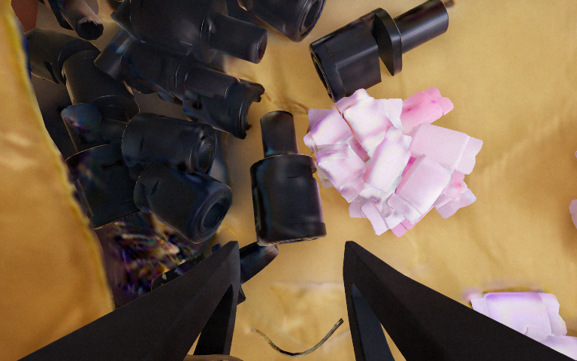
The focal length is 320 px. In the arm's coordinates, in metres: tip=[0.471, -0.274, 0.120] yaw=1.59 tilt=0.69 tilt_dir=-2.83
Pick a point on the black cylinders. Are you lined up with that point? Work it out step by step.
Black cylinders: pixel (143, 180)
Going straight down, the gripper lands at: (303, 255)
Gap right in the picture ≈ -0.060 m
Gap up in the picture ≈ 0.029 m
Picture right, in the arm's axes = (cos(yaw), sin(yaw)) = (cos(1.59), sin(1.59)) = (-0.019, 1.000)
Picture up, in the arm's axes = (-sin(yaw), cos(yaw)) = (-1.000, -0.019)
Move = gap right × picture right + gap up × picture up = -0.060 × (-0.019, 1.000) + 0.029 × (-1.000, -0.019) = (-0.028, -0.061) m
Target = tip + move = (0.471, -0.274) + (-0.028, -0.061) = (0.443, -0.335) m
Distance to move = √((-0.028)² + (-0.061)²) = 0.067 m
Lined up (within 0.02 m)? 0.067 ≥ 0.02, so no
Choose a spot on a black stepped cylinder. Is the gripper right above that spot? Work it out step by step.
Black stepped cylinder: pixel (294, 186)
Going straight down, the gripper lands at: (303, 255)
Gap right in the picture ≈ 0.000 m
Gap up in the picture ≈ 0.024 m
Picture right, in the arm's axes = (cos(yaw), sin(yaw)) = (cos(1.59), sin(1.59)) = (-0.019, 1.000)
Picture up, in the arm's axes = (-sin(yaw), cos(yaw)) = (-1.000, -0.019)
Move = gap right × picture right + gap up × picture up = 0.000 × (-0.019, 1.000) + 0.024 × (-1.000, -0.019) = (-0.024, 0.000) m
Target = tip + move = (0.471, -0.274) + (-0.024, 0.000) = (0.447, -0.274) m
Distance to move = √((-0.024)² + 0.000²) = 0.024 m
Lined up (within 0.02 m)? 0.024 ≥ 0.02, so no
